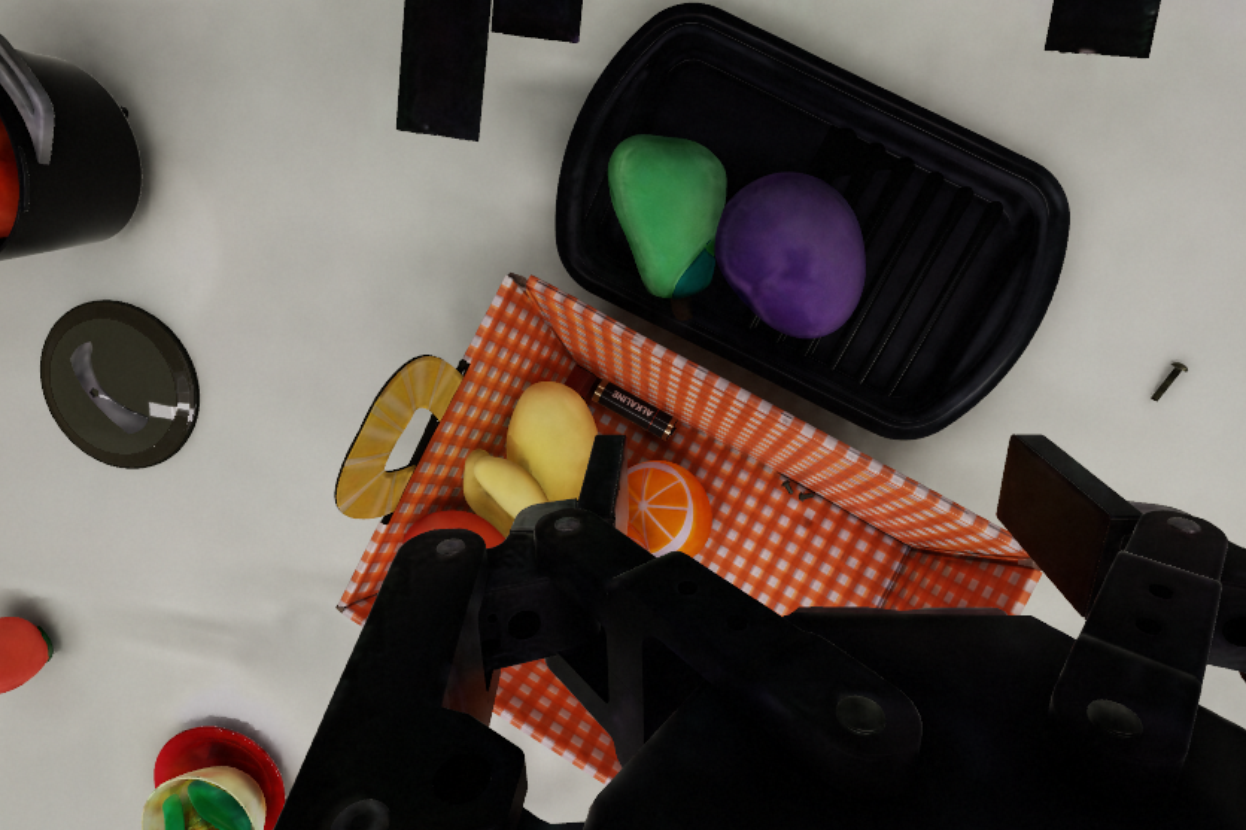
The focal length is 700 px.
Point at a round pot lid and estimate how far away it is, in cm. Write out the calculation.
Location: (148, 397)
Endpoints: (56, 321), (182, 446)
Span in the image = √((182 − 56)² + (446 − 321)²) = 177 px
Physical span ≈ 11.2 cm
Distance from the camera = focal length × physical span ÷ span in the image = 700 × 11.2 ÷ 177 = 44.3 cm
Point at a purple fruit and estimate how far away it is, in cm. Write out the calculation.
Location: (783, 222)
Endpoints: (736, 193), (853, 310)
Span in the image = √((853 − 736)² + (310 − 193)²) = 165 px
Physical span ≈ 8.2 cm
Distance from the camera = focal length × physical span ÷ span in the image = 700 × 8.2 ÷ 165 = 34.8 cm
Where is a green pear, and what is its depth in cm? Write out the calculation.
Location: (659, 204)
Endpoints: (666, 137), (666, 298)
Span in the image = 298 − 137 = 161 px
Physical span ≈ 7.7 cm
Distance from the camera = focal length × physical span ÷ span in the image = 700 × 7.7 ÷ 161 = 33.5 cm
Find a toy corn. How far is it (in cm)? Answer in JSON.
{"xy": [213, 814], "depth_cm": 46.2}
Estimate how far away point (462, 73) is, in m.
0.392
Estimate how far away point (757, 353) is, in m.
0.372
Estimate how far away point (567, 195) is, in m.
0.368
